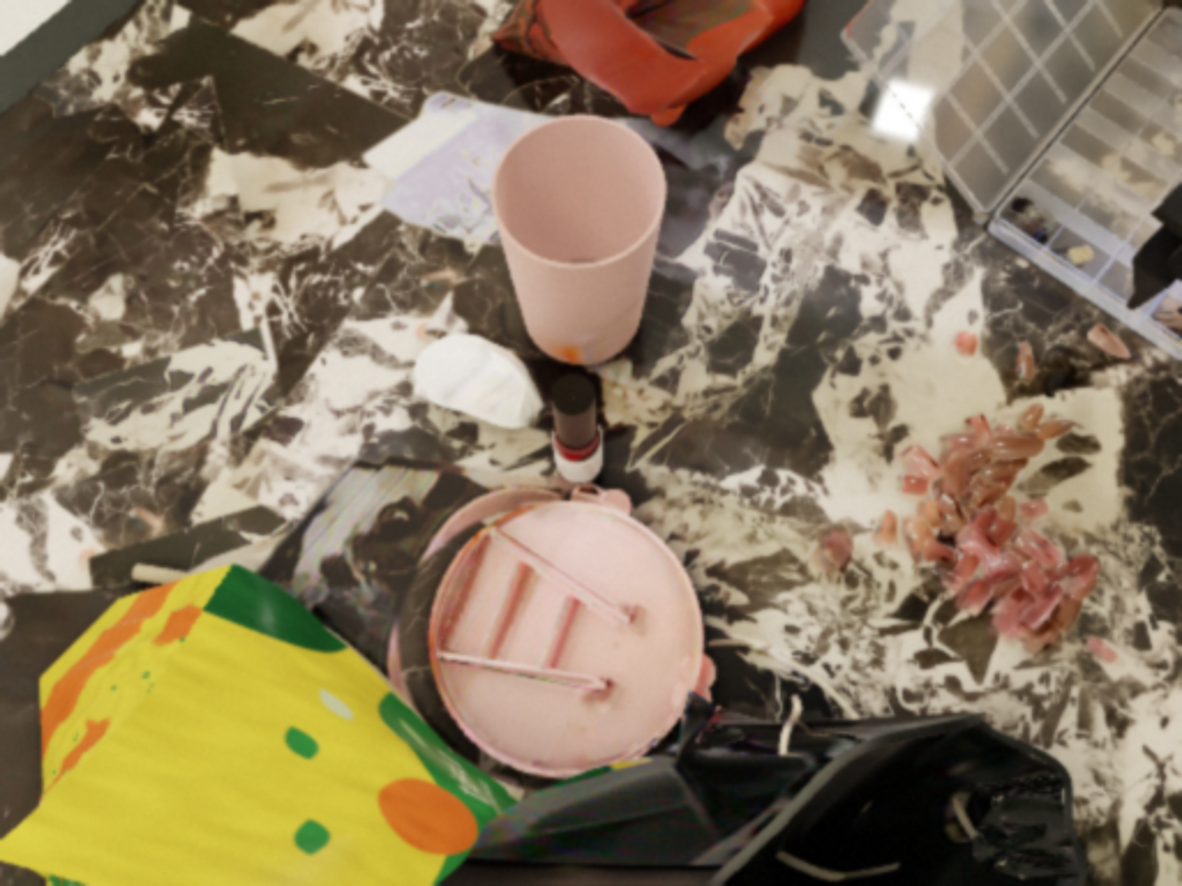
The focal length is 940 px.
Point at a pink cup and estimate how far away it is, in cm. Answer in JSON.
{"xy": [612, 199], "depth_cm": 49.3}
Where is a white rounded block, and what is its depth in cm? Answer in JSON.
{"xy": [504, 379], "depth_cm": 51.4}
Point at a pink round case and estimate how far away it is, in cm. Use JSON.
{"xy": [548, 674], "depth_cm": 47.5}
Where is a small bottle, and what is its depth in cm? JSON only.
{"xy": [569, 439], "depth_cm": 45.1}
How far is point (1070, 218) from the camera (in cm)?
54.2
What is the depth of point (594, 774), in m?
0.42
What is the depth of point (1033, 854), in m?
0.40
